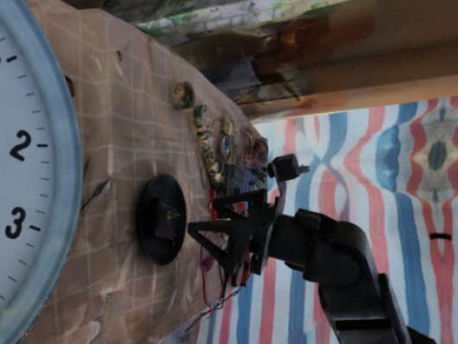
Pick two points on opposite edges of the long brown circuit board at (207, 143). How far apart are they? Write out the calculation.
Actual size ≈ 15.1 cm
Opposite edges: (195, 106), (220, 181)
Size in pixels = √((220 - 195)² + (181 - 106)²) = 79 px
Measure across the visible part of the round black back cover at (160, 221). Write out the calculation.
Actual size ≈ 13.0 cm
Opposite edges: (160, 173), (160, 265)
Size in pixels = 265 - 173 = 92 px
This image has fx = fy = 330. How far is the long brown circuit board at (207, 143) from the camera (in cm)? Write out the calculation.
Depth = focal length × actual size / size in pixels = 330 × 15.1 / 79 = 63.1 cm
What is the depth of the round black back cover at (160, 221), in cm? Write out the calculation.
Depth = focal length × actual size / size in pixels = 330 × 13.0 / 92 = 46.6 cm
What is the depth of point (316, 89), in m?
1.074
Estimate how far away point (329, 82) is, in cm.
105.7
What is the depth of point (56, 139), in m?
0.257
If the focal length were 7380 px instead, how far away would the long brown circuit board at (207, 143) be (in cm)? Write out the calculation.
Depth = focal length × actual size / size in pixels = 7380 × 15.1 / 79 = 1410.6 cm
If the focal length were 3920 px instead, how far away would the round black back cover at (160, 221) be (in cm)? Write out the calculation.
Depth = focal length × actual size / size in pixels = 3920 × 13.0 / 92 = 553.9 cm
